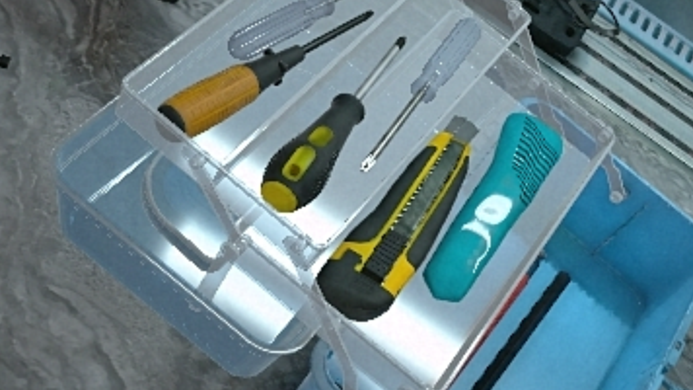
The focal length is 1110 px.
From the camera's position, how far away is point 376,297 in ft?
1.76

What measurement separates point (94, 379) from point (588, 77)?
458mm

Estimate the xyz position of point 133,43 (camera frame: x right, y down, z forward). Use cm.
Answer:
(-13.1, -9.3, 68.2)

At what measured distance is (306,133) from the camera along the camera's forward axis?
52.9 centimetres

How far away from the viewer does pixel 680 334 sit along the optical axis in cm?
63.0

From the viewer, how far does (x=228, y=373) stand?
0.59m

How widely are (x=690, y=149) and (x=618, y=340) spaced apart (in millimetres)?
209

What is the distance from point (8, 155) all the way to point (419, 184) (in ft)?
0.73

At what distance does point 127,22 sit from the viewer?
690 mm

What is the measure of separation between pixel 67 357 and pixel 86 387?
1.8cm

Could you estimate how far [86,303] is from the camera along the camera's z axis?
57.8 centimetres

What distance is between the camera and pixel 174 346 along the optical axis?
584 mm

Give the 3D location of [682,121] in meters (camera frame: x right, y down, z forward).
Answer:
(0.258, -0.056, 0.854)

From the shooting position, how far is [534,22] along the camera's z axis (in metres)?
0.83
